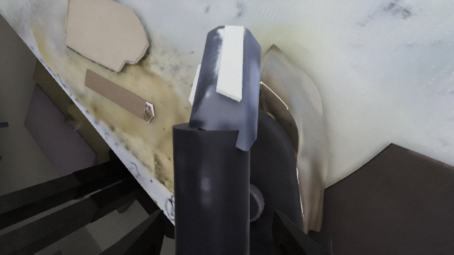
The lateral move that lines the hand up with the beige cardboard template seen at (93, 38) is 16.8cm left.
The lateral offset of the flat brown strip seen at (129, 99) from the gripper fingertips is 11.8cm left.
The horizontal offset in the image from the tool tip to point (443, 191) is 15.3cm right.
The axial distance from the jaws to point (320, 236) is 2.2cm.
The gap between the jaw tips and point (355, 187) is about 11.8cm.
In this camera frame, the fingers aim at the beige cardboard template seen at (93, 38) once they move up.
In the plane normal to the approach direction, the tool must move to align with point (320, 236) by 7.1cm right and 3.8cm down.
